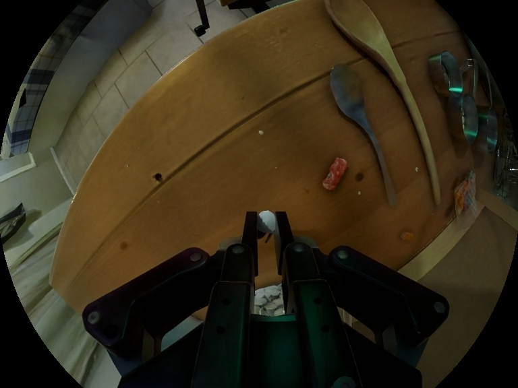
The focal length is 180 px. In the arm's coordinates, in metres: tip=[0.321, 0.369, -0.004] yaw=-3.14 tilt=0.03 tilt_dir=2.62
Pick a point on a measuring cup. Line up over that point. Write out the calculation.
Measuring cup: pixel (450, 127)
Going straight down, the gripper lands at: (262, 194)
Offset right in the image ≈ 0.254 m
Offset up in the image ≈ 0.098 m
Image right, in the arm's axes = (cos(yaw), sin(yaw)) = (cos(-3.14), sin(-3.14)) = (-1.000, -0.002)
Image up, in the arm's axes = (-sin(yaw), cos(yaw)) = (0.002, -1.000)
Move = offset right · image right + offset up · image up = 0.254 · (-1.000, -0.002) + 0.098 · (0.002, -1.000) = (-0.254, -0.099) m
Goal = tip + move = (0.321, 0.369) + (-0.254, -0.099) = (0.067, 0.270) m
Distance to move = √((-0.254)² + (-0.099)²) = 0.273 m
Lined up before the move (within 0.02 m)? 0.273 ≥ 0.02, so no
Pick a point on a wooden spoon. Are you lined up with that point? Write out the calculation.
Wooden spoon: pixel (372, 37)
Going straight down, the gripper lands at: (262, 194)
Offset right in the image ≈ 0.105 m
Offset up in the image ≈ 0.165 m
Image right, in the arm's axes = (cos(yaw), sin(yaw)) = (cos(-3.14), sin(-3.14)) = (-1.000, -0.002)
Image up, in the arm's axes = (-sin(yaw), cos(yaw)) = (0.002, -1.000)
Move = offset right · image right + offset up · image up = 0.105 · (-1.000, -0.002) + 0.165 · (0.002, -1.000) = (-0.105, -0.165) m
Goal = tip + move = (0.321, 0.369) + (-0.105, -0.165) = (0.216, 0.204) m
Distance to move = √((-0.105)² + (-0.165)²) = 0.196 m
Lined up (within 0.02 m)? 0.196 ≥ 0.02, so no
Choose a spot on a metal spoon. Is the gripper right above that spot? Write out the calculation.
Metal spoon: pixel (354, 101)
Going straight down, the gripper lands at: (262, 194)
Offset right in the image ≈ 0.083 m
Offset up in the image ≈ 0.092 m
Image right, in the arm's axes = (cos(yaw), sin(yaw)) = (cos(-3.14), sin(-3.14)) = (-1.000, -0.002)
Image up, in the arm's axes = (-sin(yaw), cos(yaw)) = (0.002, -1.000)
Move = offset right · image right + offset up · image up = 0.083 · (-1.000, -0.002) + 0.092 · (0.002, -1.000) = (-0.083, -0.092) m
Goal = tip + move = (0.321, 0.369) + (-0.083, -0.092) = (0.238, 0.277) m
Distance to move = √((-0.083)² + (-0.092)²) = 0.124 m
Lined up (within 0.02 m)? 0.124 ≥ 0.02, so no
